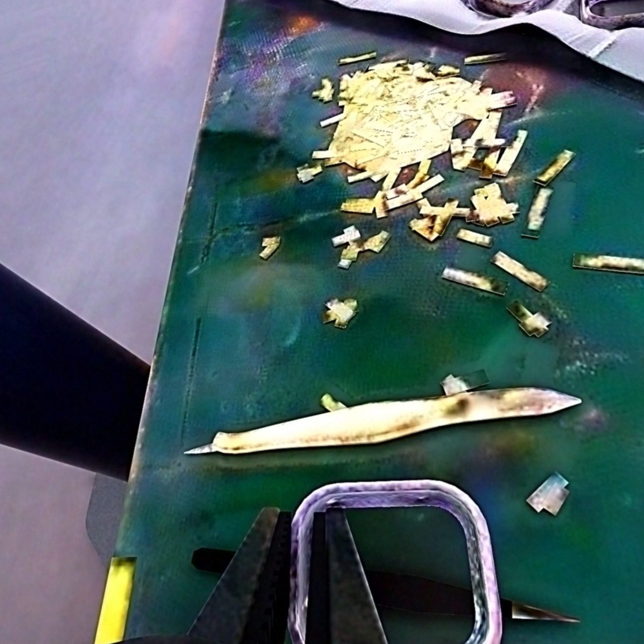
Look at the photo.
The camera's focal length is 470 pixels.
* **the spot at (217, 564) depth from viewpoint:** 0.181 metres
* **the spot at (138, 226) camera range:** 1.443 metres
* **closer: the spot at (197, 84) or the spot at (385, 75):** The spot at (385, 75)
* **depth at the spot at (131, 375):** 0.659 metres
